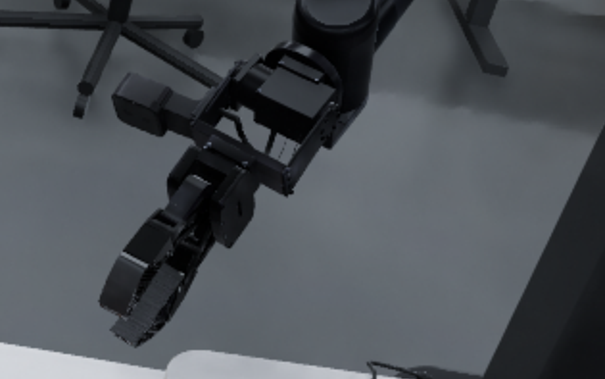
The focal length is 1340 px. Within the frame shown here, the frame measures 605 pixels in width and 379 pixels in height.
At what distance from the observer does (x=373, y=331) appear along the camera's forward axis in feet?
8.780

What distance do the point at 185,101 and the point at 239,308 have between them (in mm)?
1476

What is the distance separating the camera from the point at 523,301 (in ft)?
6.178

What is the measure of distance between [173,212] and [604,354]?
86.4cm

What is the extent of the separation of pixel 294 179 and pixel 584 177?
717 millimetres

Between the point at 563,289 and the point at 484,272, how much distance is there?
123.5cm

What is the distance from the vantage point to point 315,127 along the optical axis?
1.153 m

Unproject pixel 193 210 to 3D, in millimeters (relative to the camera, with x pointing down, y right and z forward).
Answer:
(17, -90, 1106)

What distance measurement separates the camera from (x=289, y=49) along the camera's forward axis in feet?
3.881

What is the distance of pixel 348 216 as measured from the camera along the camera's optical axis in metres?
3.046

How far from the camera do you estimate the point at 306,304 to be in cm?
269.1

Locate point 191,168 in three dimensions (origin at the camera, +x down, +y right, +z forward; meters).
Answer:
(-0.018, -0.093, 1.116)

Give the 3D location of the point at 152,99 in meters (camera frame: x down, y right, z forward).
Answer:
(-0.078, -0.130, 1.167)

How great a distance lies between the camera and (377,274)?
2868 millimetres

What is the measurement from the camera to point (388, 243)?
9.819 feet

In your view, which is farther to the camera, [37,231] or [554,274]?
[37,231]

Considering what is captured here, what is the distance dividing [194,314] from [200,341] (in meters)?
0.082

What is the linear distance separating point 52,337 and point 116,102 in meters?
1.271

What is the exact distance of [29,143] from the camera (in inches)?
115.39
